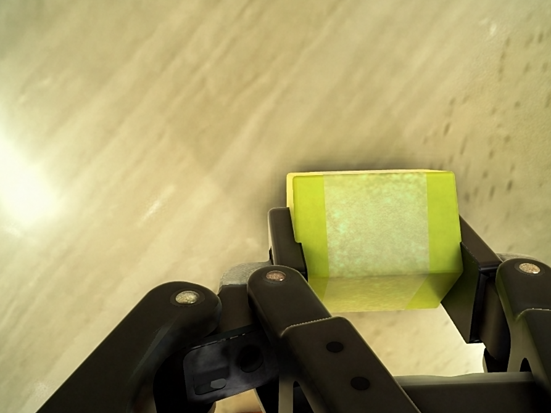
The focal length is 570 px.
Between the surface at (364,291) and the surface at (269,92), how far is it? The surface at (364,291) lies at a distance from the surface at (269,92) of about 61 mm.
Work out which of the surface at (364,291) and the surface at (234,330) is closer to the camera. Weighing the surface at (364,291) against the surface at (234,330) for camera distance, the nearer is the surface at (234,330).
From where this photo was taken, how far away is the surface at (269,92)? Looking through the camera, the surface at (269,92) is about 161 mm away.
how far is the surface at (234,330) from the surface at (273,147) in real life The distance of the surface at (273,147) from the surface at (234,330) is about 70 mm.
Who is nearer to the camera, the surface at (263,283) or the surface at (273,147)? Measured from the camera, the closer of the surface at (263,283) and the surface at (273,147) is the surface at (263,283).
